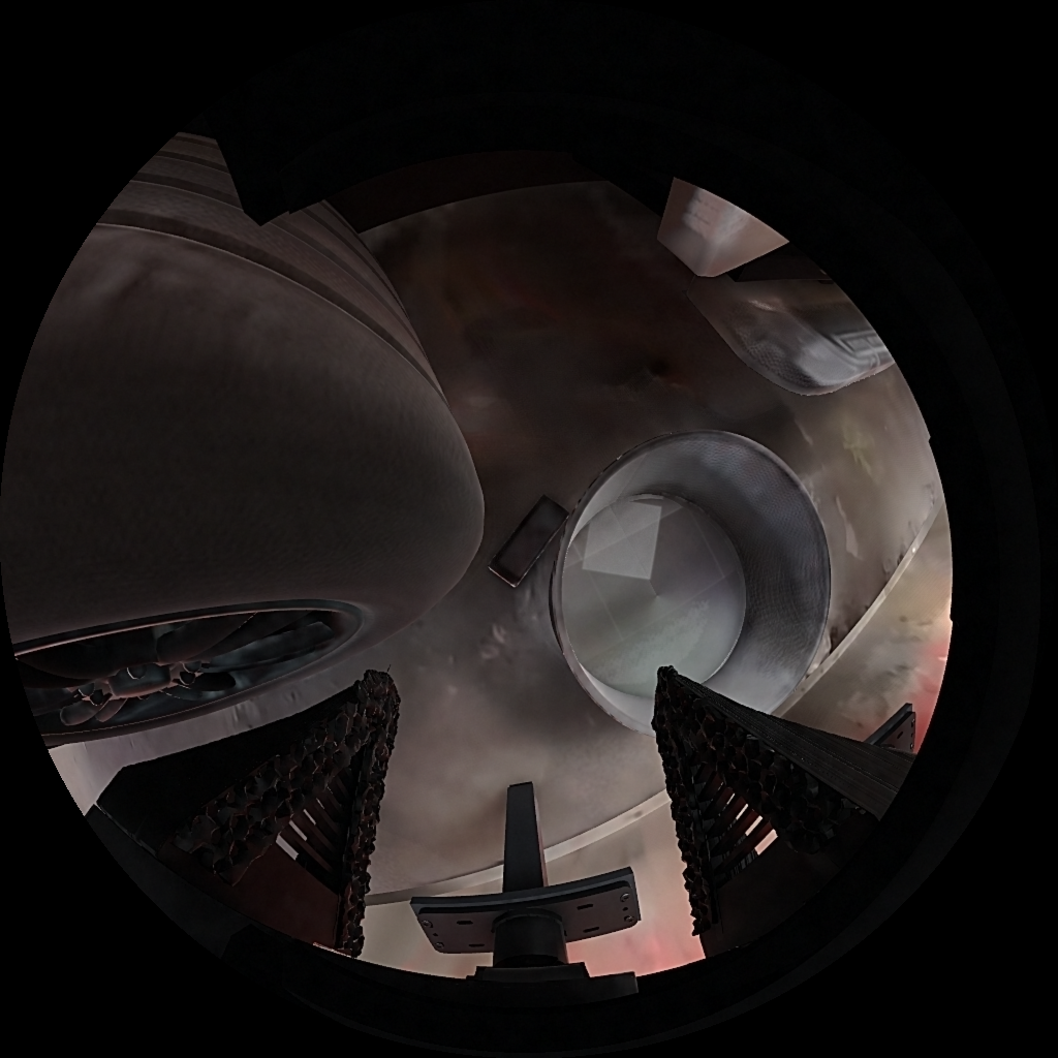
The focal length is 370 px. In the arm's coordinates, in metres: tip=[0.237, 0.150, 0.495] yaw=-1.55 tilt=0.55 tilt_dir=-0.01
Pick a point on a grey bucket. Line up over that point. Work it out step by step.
Grey bucket: at (752, 618)
Going straight down, the gripper lands at: (519, 629)
Error right in the picture: about 0.303 m
Error up in the picture: about 0.001 m
Picture right, in the arm's axes = (cos(yaw), sin(yaw)) = (cos(-1.55), sin(-1.55)) = (0.021, -1.000)
Picture up, in the arm's axes = (-sin(yaw), cos(yaw)) = (1.000, 0.021)
Move = error right * picture right + error up * picture up = 0.303 * (0.021, -1.000) + 0.001 * (1.000, 0.021) = (0.007, -0.303) m
New position = tip + move = (0.237, 0.150) + (0.007, -0.303) = (0.244, -0.153) m
Length of the move = sqrt(0.007^2 + (-0.303)^2) = 0.303 m
Lined up already (within 0.02 m)? 0.303 >= 0.02, so no
